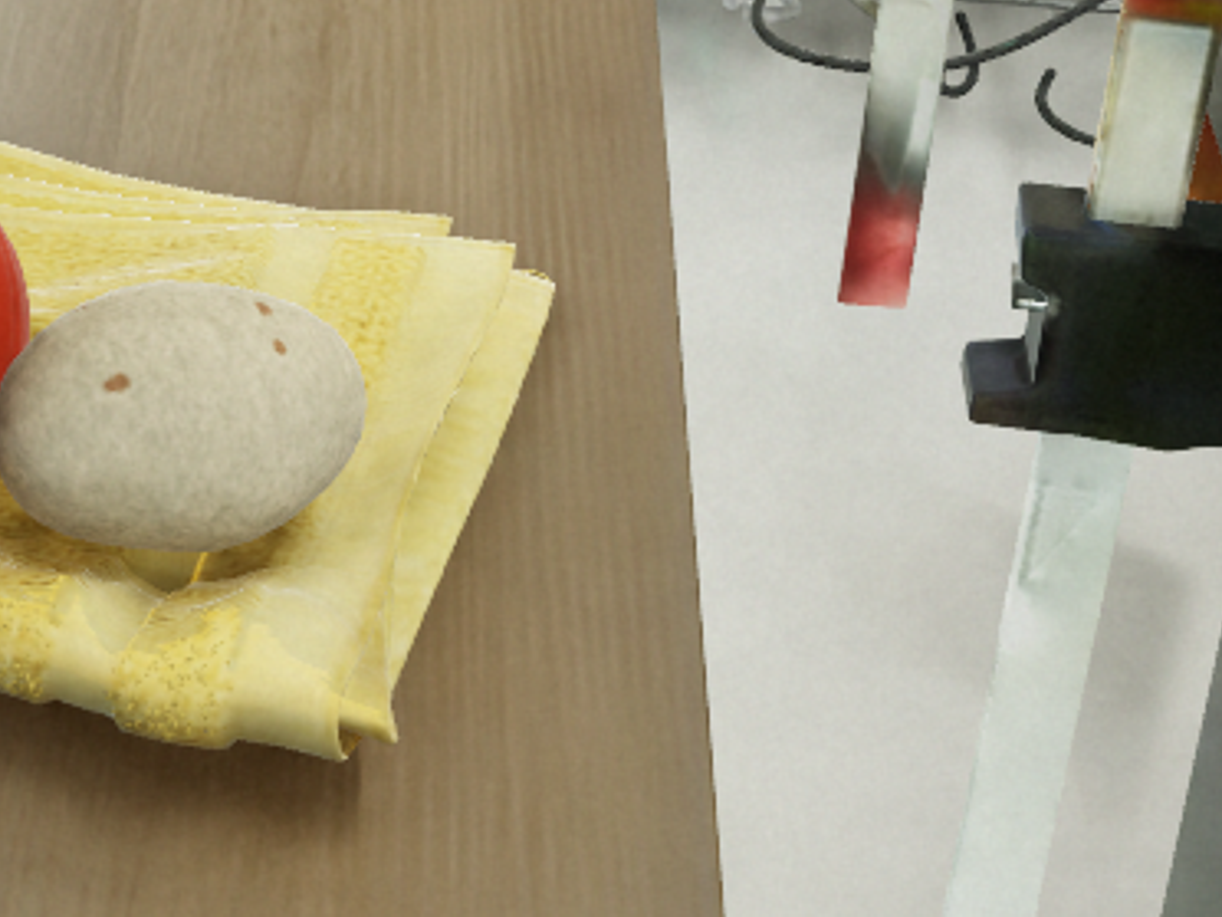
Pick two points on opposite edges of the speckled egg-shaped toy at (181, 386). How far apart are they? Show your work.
Actual size: about 4.1 cm
Edge pixels: (163, 551), (193, 282)
Apparent size = sqrt((193 - 163)^2 + (551 - 282)^2) = 271 px
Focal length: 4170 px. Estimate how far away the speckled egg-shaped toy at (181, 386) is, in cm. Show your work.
Depth = focal length * actual size / apparent size = 4170 * 4.1 / 271 = 63.1 cm
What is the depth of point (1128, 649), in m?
1.887
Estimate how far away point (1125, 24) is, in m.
0.731
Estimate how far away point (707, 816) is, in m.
0.642
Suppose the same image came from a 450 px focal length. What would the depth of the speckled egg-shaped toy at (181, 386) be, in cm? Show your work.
Depth = focal length * actual size / apparent size = 450 * 4.1 / 271 = 6.8 cm
